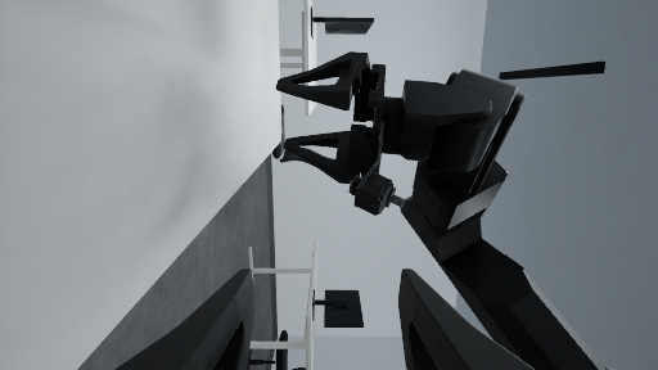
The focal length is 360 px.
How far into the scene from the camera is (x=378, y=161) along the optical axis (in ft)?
1.044

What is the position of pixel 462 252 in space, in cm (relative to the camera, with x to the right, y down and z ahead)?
(21.6, 10.9, 59.0)

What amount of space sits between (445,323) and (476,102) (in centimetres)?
29.8

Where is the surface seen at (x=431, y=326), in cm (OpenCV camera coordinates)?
(2.2, 3.1, 7.8)

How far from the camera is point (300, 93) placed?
1.087 feet

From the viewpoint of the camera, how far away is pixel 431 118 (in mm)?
320

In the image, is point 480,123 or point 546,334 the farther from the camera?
point 546,334

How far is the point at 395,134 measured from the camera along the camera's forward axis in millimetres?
342

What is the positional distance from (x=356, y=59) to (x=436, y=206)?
255 mm

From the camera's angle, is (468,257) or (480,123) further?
(468,257)

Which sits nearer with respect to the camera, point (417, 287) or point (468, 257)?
point (417, 287)

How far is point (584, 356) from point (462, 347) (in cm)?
52.7

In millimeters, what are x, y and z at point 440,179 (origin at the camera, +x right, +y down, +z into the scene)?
(148, -8, 485)

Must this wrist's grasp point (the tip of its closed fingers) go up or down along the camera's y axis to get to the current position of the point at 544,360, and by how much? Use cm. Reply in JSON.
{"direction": "down", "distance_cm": 19.4}

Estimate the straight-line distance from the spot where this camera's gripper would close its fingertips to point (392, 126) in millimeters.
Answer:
253

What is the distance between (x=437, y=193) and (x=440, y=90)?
7.10 inches

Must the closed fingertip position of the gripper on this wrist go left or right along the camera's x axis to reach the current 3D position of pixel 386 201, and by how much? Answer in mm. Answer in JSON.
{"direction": "right", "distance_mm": 49}

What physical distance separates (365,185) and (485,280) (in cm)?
33.8

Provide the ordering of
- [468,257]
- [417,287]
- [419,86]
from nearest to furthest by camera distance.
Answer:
1. [417,287]
2. [419,86]
3. [468,257]

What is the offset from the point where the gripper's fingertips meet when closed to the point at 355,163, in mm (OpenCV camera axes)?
(28, -52, 262)

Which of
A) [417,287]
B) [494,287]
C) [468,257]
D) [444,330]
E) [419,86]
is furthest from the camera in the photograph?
[468,257]

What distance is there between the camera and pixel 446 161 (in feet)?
1.175

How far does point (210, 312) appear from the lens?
0.079m

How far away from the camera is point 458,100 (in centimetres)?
33.3

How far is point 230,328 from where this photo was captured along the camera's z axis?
8.5cm

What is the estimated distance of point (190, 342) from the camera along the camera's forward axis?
68 mm
